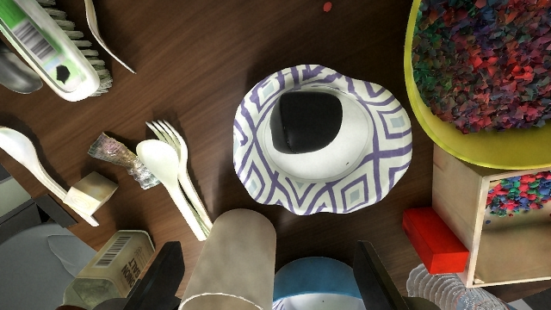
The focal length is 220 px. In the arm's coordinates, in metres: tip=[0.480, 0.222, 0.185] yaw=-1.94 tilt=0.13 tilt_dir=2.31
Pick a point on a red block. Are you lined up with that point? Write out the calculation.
Red block: pixel (428, 234)
Going straight down, the gripper lands at: (278, 149)
Offset right in the picture ≈ 0.147 m
Offset up in the picture ≈ -0.071 m
Picture right, in the arm's axes = (cos(yaw), sin(yaw)) = (cos(-1.94), sin(-1.94)) = (-0.361, -0.933)
Picture up, in the arm's axes = (-sin(yaw), cos(yaw)) = (0.933, -0.361)
Move = offset right × picture right + offset up × picture up = 0.147 × (-0.361, -0.933) + (-0.071) × (0.933, -0.361) = (-0.119, -0.112) m
New position = tip + move = (0.480, 0.222) + (-0.119, -0.112) = (0.361, 0.110) m
Length of the move = √((-0.119)² + (-0.112)²) = 0.163 m
Lined up (within 0.02 m)? 0.163 ≥ 0.02, so no
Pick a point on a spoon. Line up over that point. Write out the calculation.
Spoon: pixel (164, 157)
Going straight down, the gripper lands at: (278, 149)
Offset right in the picture ≈ -0.116 m
Offset up in the picture ≈ -0.010 m
Picture right, in the arm's axes = (cos(yaw), sin(yaw)) = (cos(-1.94), sin(-1.94)) = (-0.361, -0.933)
Picture up, in the arm's axes = (-sin(yaw), cos(yaw)) = (0.933, -0.361)
Move = offset right × picture right + offset up × picture up = -0.116 × (-0.361, -0.933) + (-0.010) × (0.933, -0.361) = (0.033, 0.112) m
New position = tip + move = (0.480, 0.222) + (0.033, 0.112) = (0.513, 0.334) m
Length of the move = √(0.033² + 0.112²) = 0.117 m
Lined up before the move (within 0.02 m)? 0.117 ≥ 0.02, so no
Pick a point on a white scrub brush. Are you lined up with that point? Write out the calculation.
White scrub brush: pixel (35, 26)
Going straight down, the gripper lands at: (278, 149)
Offset right in the picture ≈ -0.173 m
Offset up in the picture ≈ 0.107 m
Picture right, in the arm's axes = (cos(yaw), sin(yaw)) = (cos(-1.94), sin(-1.94)) = (-0.361, -0.933)
Picture up, in the arm's axes = (-sin(yaw), cos(yaw)) = (0.933, -0.361)
Move = offset right × picture right + offset up × picture up = -0.173 × (-0.361, -0.933) + 0.107 × (0.933, -0.361) = (0.162, 0.123) m
New position = tip + move = (0.480, 0.222) + (0.162, 0.123) = (0.642, 0.345) m
Length of the move = √(0.162² + 0.123²) = 0.203 m
Lined up (within 0.02 m)? 0.203 ≥ 0.02, so no
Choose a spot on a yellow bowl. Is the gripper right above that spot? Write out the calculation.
Yellow bowl: pixel (514, 139)
Going straight down, the gripper lands at: (278, 149)
Offset right in the picture ≈ 0.169 m
Offset up in the picture ≈ 0.033 m
Picture right, in the arm's axes = (cos(yaw), sin(yaw)) = (cos(-1.94), sin(-1.94)) = (-0.361, -0.933)
Picture up, in the arm's axes = (-sin(yaw), cos(yaw)) = (0.933, -0.361)
Move = offset right × picture right + offset up × picture up = 0.169 × (-0.361, -0.933) + 0.033 × (0.933, -0.361) = (-0.030, -0.170) m
New position = tip + move = (0.480, 0.222) + (-0.030, -0.170) = (0.450, 0.052) m
Length of the move = √((-0.030)² + (-0.170)²) = 0.173 m
Lined up (within 0.02 m)? 0.173 ≥ 0.02, so no
